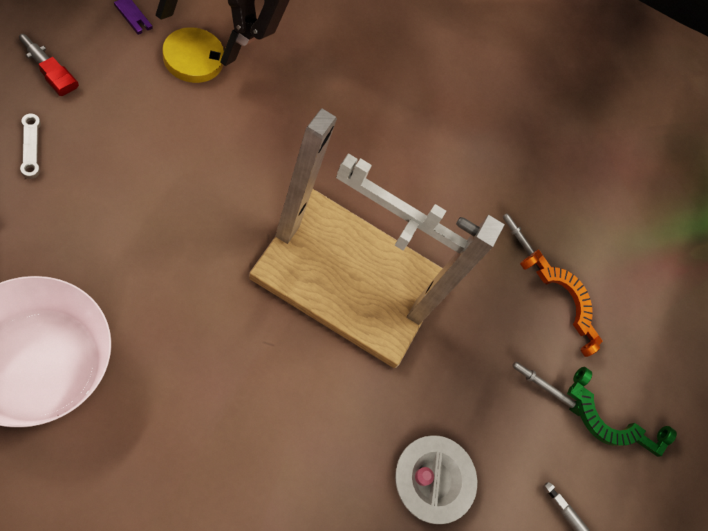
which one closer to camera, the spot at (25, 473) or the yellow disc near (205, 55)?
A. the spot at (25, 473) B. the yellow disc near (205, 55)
A.
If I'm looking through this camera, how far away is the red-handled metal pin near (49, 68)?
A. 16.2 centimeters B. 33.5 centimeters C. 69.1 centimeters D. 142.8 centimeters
C.
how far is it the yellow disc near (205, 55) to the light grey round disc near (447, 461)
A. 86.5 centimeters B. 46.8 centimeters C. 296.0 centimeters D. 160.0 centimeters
B.
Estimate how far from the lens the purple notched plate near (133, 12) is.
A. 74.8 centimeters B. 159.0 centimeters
A.
